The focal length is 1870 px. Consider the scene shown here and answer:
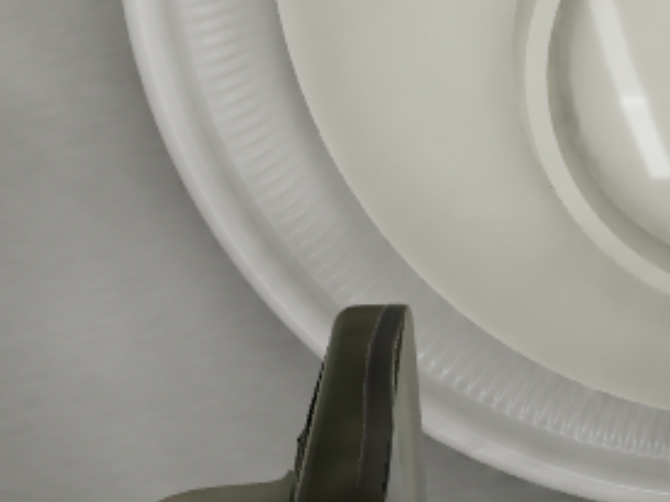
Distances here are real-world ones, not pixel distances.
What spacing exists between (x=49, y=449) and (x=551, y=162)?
0.559 ft

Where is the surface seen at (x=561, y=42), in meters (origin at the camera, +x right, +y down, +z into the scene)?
(0.032, -0.030, 0.264)

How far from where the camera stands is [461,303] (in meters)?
0.307

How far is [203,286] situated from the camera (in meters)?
0.379

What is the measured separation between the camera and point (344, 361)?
147 millimetres

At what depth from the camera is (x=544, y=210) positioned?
279 mm

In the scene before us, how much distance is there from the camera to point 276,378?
385mm

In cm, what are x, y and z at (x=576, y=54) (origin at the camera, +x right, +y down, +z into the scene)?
(3.4, -2.8, 26.4)

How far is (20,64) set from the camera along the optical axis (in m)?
0.364

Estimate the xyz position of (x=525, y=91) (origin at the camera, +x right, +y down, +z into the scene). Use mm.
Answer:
(27, -22, 261)

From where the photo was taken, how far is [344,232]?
354 millimetres

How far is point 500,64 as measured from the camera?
0.269 meters

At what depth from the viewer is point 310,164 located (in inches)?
13.80
